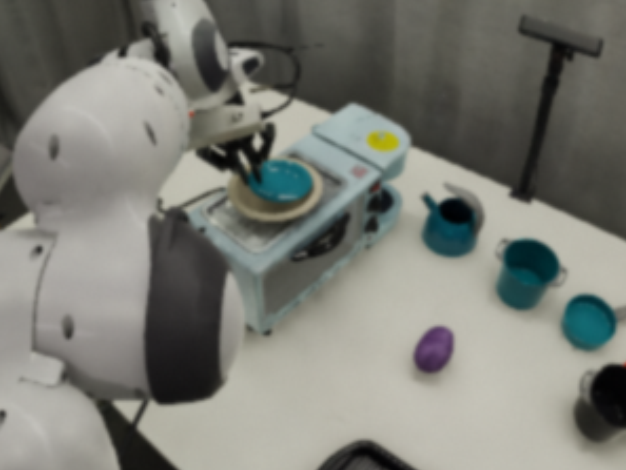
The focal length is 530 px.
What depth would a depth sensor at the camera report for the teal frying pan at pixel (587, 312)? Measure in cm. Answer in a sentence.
I'd say 96.7 centimeters.
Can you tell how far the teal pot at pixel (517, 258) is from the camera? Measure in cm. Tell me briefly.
Estimated at 103.4 centimeters.
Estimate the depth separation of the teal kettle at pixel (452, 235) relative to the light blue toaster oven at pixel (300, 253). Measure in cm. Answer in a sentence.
The gap is 20.6 centimeters.
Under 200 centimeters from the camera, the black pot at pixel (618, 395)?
yep
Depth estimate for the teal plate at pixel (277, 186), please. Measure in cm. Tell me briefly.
87.2 centimeters, roughly.
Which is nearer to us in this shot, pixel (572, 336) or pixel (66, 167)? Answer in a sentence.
Pixel (66, 167) is nearer the lens.
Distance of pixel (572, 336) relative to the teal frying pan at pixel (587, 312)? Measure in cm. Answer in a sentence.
My estimate is 8.7 centimeters.
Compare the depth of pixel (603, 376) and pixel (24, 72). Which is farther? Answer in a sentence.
The farther one is pixel (24, 72).
